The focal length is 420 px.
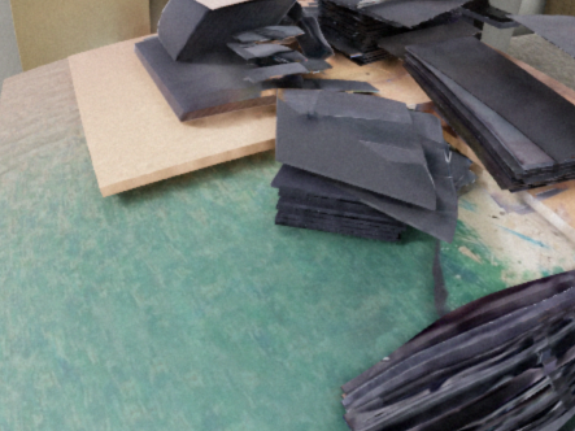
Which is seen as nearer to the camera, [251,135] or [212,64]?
[251,135]

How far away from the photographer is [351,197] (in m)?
0.319

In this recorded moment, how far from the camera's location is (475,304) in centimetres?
28.6

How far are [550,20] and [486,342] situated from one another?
386mm

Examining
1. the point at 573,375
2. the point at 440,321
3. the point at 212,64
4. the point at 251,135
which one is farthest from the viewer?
the point at 212,64

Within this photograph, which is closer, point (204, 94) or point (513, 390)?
point (513, 390)

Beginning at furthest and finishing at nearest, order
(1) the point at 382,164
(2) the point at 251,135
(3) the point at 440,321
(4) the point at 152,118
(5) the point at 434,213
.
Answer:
(4) the point at 152,118
(2) the point at 251,135
(1) the point at 382,164
(5) the point at 434,213
(3) the point at 440,321

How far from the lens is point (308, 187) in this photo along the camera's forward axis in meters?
0.325

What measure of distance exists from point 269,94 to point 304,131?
10.0cm

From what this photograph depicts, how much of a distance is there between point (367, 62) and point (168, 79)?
27.2 cm

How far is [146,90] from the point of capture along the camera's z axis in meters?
0.520

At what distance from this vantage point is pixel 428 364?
0.241 meters

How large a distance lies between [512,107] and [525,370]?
0.950ft

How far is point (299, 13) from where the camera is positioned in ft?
1.596

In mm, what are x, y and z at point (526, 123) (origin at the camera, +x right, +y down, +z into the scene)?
(242, -92, 374)

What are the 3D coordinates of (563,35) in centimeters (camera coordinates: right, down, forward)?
(29.6, -19.2, 35.6)

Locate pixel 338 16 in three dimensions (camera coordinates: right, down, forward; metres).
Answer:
(0.070, -0.285, 0.555)

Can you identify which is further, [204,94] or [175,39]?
[175,39]

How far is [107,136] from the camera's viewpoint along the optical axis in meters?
0.437

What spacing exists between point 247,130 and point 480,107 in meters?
0.245

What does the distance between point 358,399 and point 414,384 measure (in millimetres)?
34

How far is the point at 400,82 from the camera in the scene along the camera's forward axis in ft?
1.675

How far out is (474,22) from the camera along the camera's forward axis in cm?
80.1
